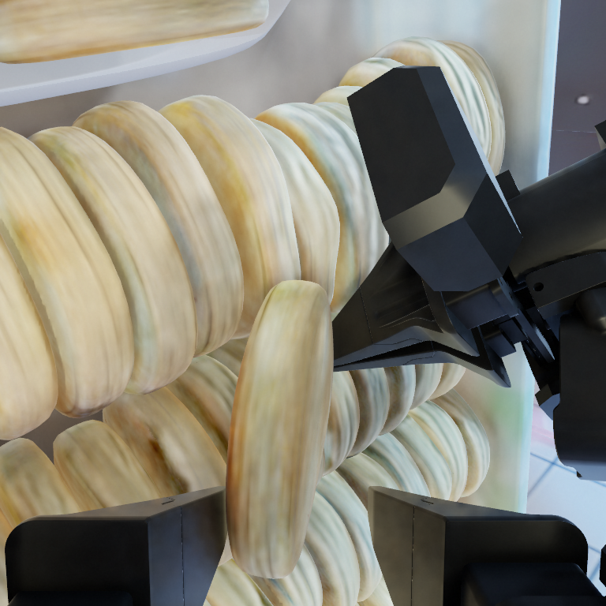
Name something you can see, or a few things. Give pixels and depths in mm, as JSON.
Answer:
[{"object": "loose cookie", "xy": [263, 527], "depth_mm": 161}]

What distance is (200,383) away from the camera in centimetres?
25.3

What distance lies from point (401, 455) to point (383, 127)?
0.263 meters

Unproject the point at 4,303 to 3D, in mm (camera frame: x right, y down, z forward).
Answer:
(-78, 0, 150)

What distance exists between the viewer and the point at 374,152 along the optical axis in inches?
6.20

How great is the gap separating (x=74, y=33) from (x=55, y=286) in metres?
0.070

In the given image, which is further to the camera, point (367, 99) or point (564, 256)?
point (564, 256)

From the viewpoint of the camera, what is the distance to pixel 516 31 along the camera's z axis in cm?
30.5

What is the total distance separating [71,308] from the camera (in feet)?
0.514

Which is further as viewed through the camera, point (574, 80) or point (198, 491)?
point (574, 80)

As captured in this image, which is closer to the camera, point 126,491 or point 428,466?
point 126,491

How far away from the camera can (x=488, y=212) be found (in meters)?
0.148

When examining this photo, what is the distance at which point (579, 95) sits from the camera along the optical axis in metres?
0.872

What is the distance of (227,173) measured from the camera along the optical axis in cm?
20.6

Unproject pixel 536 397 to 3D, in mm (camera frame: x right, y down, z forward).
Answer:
(105, 42, 259)

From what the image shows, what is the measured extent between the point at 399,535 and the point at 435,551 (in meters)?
0.026

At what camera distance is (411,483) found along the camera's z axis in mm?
371

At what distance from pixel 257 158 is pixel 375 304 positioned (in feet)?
0.247
